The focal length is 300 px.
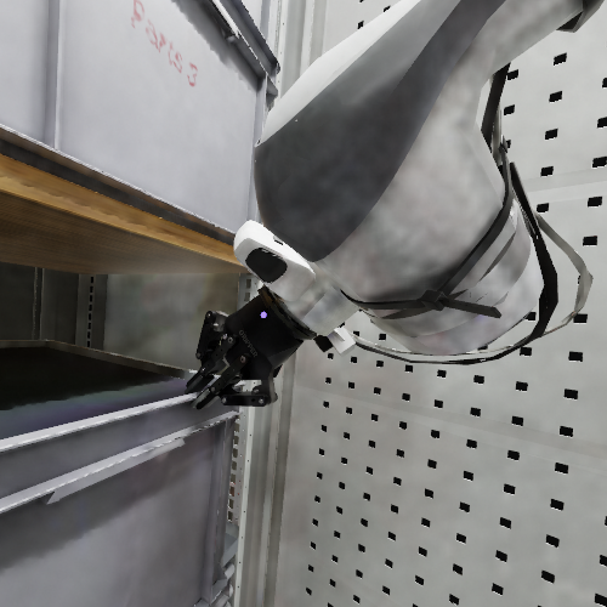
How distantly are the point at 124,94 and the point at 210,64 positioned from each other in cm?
16.2

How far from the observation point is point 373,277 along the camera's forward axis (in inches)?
6.16

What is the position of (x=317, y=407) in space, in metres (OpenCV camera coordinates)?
(0.018, 0.170, 0.465)

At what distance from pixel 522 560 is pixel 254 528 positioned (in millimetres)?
415

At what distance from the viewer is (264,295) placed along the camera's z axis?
10.90 inches

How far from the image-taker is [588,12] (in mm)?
121

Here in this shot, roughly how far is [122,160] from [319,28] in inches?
18.09

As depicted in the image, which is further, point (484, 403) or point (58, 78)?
point (484, 403)

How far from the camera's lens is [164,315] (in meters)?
0.68

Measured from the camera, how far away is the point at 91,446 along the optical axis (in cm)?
22.4

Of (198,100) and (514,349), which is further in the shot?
(198,100)

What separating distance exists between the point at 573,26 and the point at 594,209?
0.27 m

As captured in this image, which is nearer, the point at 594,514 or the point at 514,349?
the point at 514,349

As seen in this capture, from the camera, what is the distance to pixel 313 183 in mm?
120

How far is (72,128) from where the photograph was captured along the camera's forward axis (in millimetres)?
252

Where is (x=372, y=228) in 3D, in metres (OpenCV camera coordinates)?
(0.027, -0.030, 0.134)

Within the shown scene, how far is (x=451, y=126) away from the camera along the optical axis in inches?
4.86

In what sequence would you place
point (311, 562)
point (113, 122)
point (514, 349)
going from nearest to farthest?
point (514, 349) < point (113, 122) < point (311, 562)

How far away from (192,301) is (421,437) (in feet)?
1.69

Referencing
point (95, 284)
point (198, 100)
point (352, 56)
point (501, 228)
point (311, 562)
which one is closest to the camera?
point (352, 56)

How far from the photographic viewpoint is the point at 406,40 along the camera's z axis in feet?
0.37

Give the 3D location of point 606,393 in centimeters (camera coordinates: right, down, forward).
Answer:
(28.4, 9.0, 31.2)

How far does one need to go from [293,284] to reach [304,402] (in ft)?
0.95
